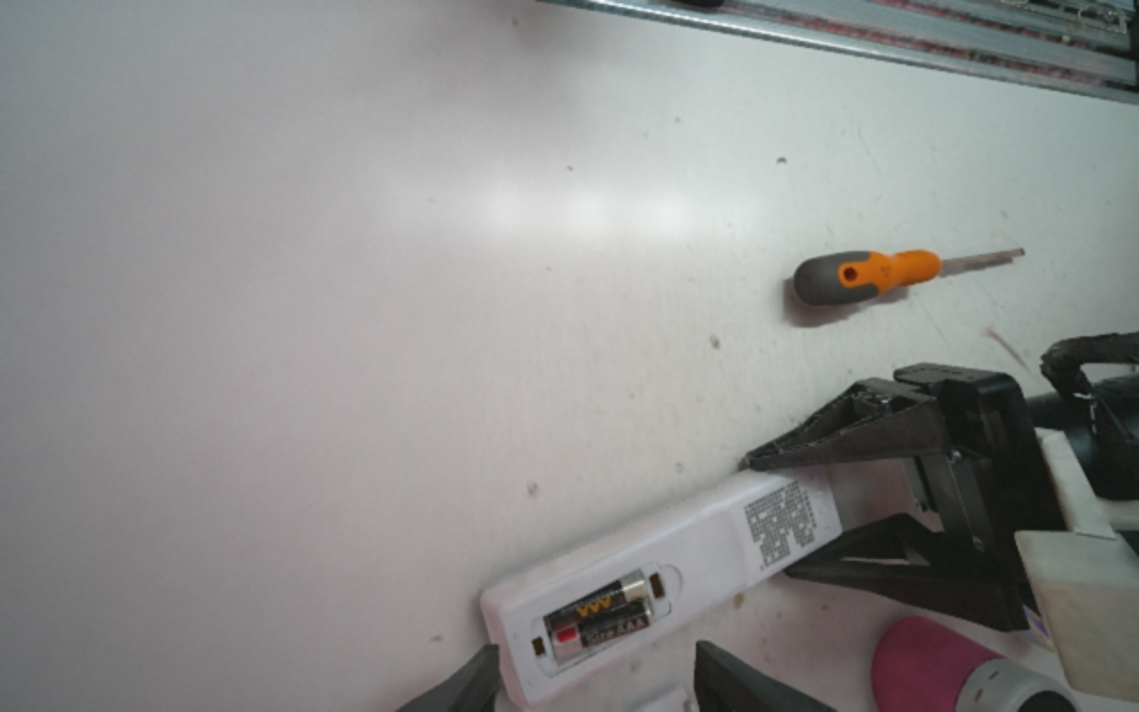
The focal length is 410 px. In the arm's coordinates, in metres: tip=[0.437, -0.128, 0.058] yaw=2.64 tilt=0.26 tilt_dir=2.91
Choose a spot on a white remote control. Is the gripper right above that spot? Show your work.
White remote control: at (743, 520)
Spot straight below the gripper: (576, 623)
Error right in the image ≈ 0.082 m
Error up in the image ≈ 0.036 m
Image right, in the arm's axes = (cos(yaw), sin(yaw)) = (cos(2.64), sin(2.64)) = (-0.877, 0.481)
Image up, in the arm's axes = (-sin(yaw), cos(yaw)) = (-0.481, -0.877)
Move = error right × image right + error up × image up = 0.082 × (-0.877, 0.481) + 0.036 × (-0.481, -0.877) = (-0.089, 0.008) m
Target = tip + move = (0.437, -0.128) + (-0.089, 0.008) = (0.348, -0.120) m
Distance to move = √((-0.089)² + 0.008²) = 0.089 m
Lined up (within 0.02 m)? 0.089 ≥ 0.02, so no
